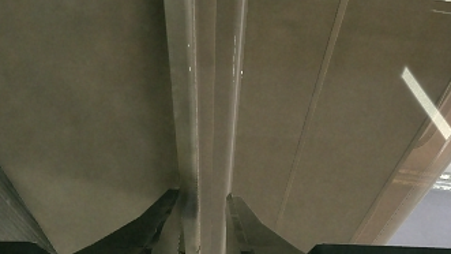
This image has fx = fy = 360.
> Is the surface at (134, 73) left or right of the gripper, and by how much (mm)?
left by 20mm
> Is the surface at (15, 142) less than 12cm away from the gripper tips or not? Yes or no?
yes
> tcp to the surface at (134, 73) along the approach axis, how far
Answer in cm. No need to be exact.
approx. 1cm
